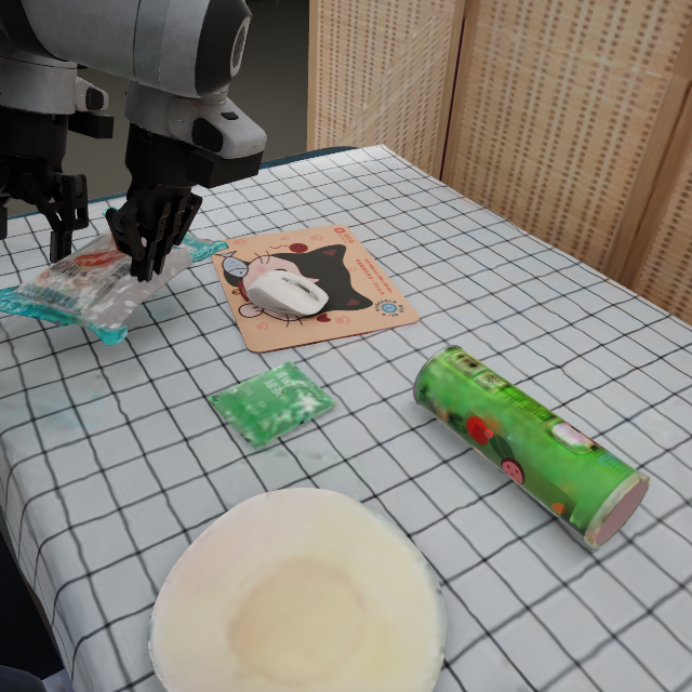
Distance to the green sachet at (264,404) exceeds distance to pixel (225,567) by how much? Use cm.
14.7 centimeters
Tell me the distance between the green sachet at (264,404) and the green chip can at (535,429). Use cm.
25.6 centimeters
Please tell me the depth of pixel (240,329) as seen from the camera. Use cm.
73.3 centimeters
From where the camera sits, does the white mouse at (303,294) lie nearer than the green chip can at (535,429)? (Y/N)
N
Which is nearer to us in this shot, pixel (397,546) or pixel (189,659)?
Pixel (189,659)
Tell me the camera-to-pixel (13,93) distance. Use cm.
64.6 centimeters
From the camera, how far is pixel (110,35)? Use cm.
46.0 centimeters
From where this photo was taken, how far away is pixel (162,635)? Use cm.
44.4 centimeters
